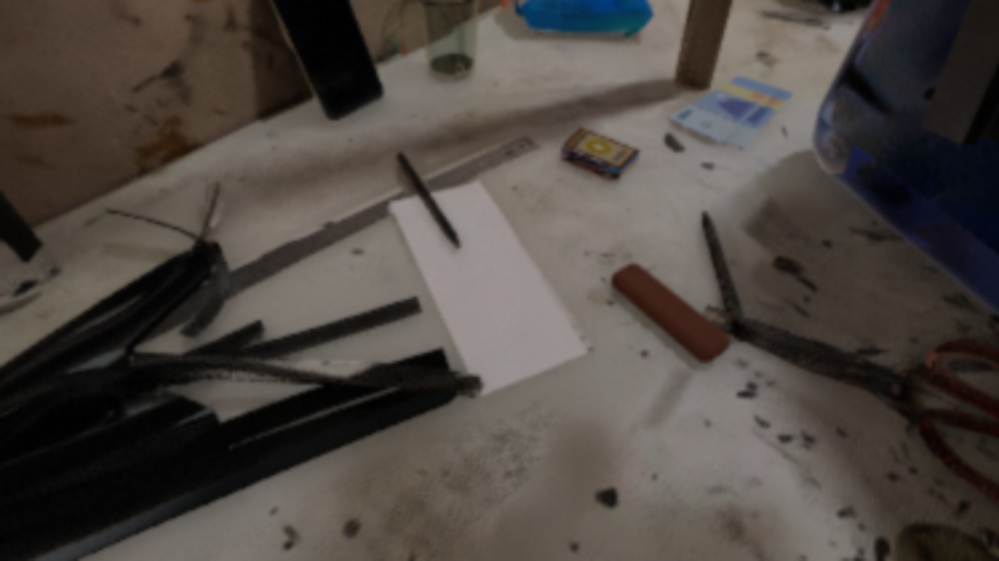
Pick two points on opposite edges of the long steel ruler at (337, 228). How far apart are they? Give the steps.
Real size: about 15.9 cm
Edges: (229, 283), (416, 189)
Size in the image = sqrt((416 - 229)^2 + (283 - 189)^2) = 209 px
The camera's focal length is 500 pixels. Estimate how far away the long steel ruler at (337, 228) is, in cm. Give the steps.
Distance = focal length * real size / size in the image = 500 * 15.9 / 209 = 38.0 cm
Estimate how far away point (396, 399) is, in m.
0.281
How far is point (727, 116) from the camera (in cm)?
48.4
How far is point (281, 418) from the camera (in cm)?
27.5
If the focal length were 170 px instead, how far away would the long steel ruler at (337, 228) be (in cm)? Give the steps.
Distance = focal length * real size / size in the image = 170 * 15.9 / 209 = 12.9 cm
